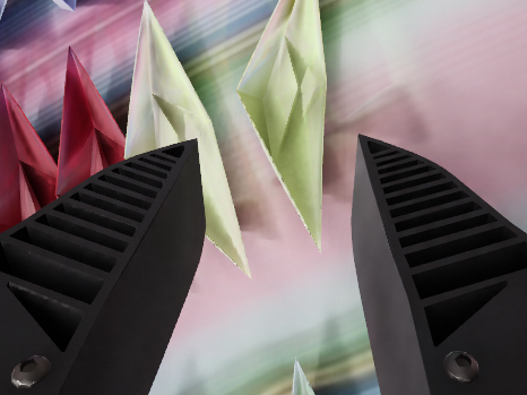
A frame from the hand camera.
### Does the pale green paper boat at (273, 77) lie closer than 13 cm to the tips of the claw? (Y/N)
Y

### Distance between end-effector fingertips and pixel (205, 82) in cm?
The gap is 7.4 cm.

